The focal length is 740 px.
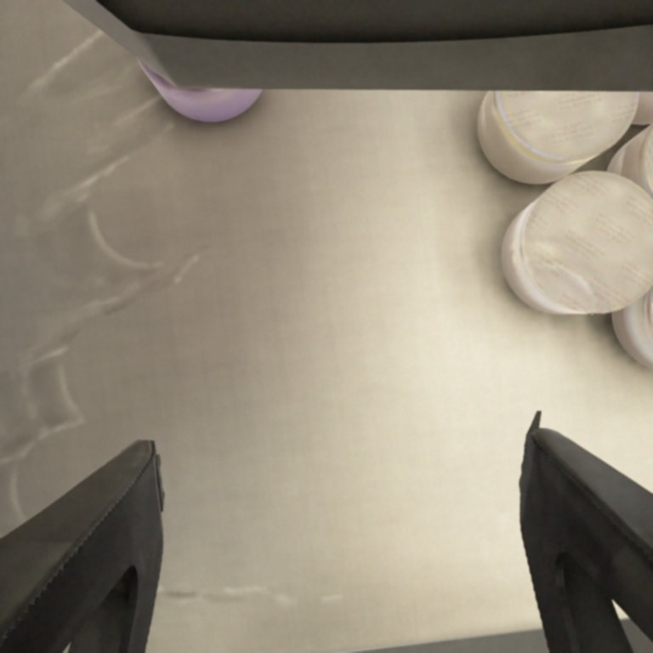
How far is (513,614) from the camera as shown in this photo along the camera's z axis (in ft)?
1.314

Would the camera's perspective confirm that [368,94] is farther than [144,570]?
Yes

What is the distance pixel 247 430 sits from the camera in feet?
1.325

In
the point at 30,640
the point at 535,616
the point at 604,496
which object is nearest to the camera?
the point at 30,640

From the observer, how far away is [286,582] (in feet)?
1.323

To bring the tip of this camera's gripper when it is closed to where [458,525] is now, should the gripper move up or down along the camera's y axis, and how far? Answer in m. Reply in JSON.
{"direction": "down", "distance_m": 0.087}

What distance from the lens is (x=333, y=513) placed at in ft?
1.322

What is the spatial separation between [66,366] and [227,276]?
0.101 m

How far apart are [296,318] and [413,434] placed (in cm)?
9.0

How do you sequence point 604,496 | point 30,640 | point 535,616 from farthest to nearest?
point 535,616
point 604,496
point 30,640

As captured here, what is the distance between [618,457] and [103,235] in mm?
306

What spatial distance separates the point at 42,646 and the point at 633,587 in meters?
0.057

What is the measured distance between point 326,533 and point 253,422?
7.3 centimetres

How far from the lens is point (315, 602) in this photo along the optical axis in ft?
1.322

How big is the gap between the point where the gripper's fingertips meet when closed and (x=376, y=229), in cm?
30.3

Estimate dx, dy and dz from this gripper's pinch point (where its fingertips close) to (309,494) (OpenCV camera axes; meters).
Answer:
(-0.012, 0.070, 0.291)

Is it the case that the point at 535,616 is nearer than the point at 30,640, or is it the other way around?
the point at 30,640

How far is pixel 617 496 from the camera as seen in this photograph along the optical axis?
0.083m

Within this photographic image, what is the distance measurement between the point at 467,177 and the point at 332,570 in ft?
0.744

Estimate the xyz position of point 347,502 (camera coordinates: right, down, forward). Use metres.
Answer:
(0.011, 0.096, 0.403)

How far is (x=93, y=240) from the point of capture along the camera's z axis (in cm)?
40.7

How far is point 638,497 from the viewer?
0.083m

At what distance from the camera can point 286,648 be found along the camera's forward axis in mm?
404

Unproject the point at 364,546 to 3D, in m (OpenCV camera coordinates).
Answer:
(0.021, 0.120, 0.403)

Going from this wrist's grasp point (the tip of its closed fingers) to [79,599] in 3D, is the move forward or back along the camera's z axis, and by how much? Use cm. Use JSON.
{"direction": "back", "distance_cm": 3.8}

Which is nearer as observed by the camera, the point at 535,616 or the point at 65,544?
the point at 65,544

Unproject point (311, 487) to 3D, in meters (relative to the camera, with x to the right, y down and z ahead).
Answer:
(-0.008, 0.088, 0.403)
